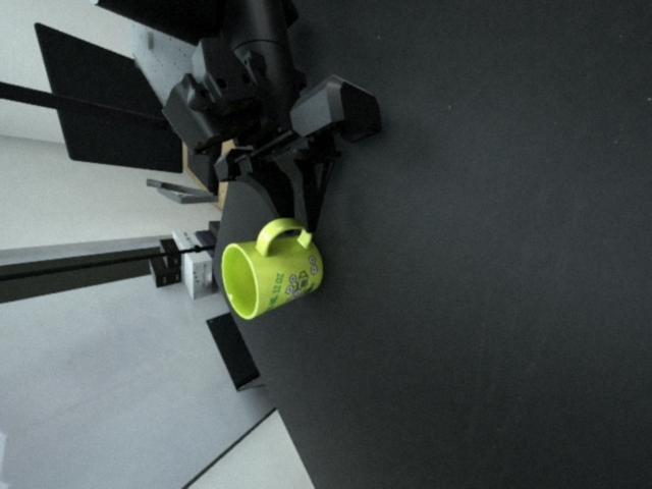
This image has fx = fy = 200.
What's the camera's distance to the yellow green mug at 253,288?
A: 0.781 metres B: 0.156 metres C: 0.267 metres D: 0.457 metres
C
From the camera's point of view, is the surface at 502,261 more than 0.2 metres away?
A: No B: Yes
A
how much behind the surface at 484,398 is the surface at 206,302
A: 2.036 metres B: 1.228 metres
B
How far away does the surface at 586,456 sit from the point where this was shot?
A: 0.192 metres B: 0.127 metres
B
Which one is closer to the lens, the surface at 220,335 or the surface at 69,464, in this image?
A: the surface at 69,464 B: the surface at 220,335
A
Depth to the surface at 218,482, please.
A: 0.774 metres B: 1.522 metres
A
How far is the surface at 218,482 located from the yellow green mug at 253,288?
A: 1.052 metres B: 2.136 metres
A
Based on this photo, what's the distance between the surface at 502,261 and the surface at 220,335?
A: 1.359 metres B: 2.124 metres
A
